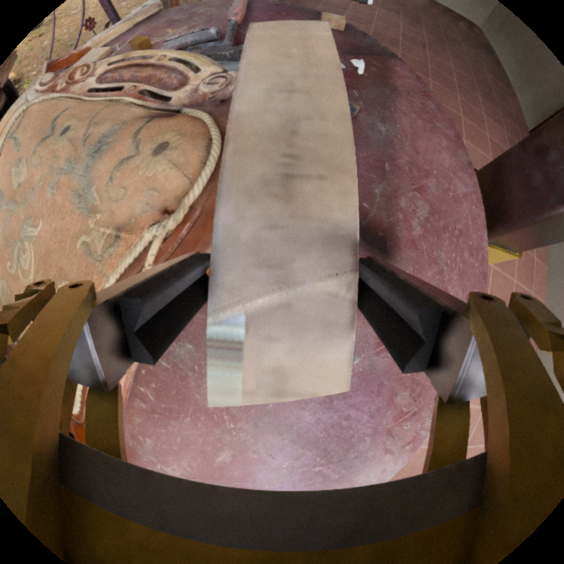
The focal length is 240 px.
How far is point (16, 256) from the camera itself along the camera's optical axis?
186 mm

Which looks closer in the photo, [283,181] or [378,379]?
[283,181]

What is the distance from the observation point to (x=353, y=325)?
0.348 feet

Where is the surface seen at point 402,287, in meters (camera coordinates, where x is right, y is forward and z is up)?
(0.037, 0.069, -0.002)

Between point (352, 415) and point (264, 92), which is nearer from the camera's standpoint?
point (264, 92)

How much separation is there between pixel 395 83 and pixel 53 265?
57.4 centimetres

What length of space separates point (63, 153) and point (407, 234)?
43.4cm

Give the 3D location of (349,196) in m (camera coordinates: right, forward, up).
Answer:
(0.032, 0.109, 0.041)

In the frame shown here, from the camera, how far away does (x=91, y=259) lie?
0.608 ft

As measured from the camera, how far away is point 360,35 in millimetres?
309

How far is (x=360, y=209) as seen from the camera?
0.890ft

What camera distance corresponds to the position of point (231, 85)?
0.660 feet

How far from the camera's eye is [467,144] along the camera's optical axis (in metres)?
1.173

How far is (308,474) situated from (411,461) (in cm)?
129.0

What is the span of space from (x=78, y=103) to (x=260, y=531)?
44.3 centimetres

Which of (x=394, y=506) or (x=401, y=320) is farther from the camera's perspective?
(x=401, y=320)

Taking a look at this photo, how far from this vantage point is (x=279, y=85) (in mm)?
115

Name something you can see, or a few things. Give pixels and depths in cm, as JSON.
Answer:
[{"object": "pale wooden slat", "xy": [269, 277], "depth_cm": 10.8}]
